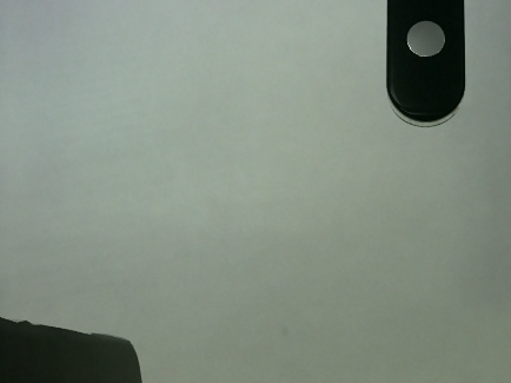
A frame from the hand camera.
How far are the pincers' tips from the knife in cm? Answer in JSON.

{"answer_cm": 5.5}

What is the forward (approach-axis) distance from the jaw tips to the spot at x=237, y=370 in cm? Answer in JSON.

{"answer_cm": 11.7}

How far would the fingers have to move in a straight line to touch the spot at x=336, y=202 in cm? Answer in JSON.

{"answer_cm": 15.6}

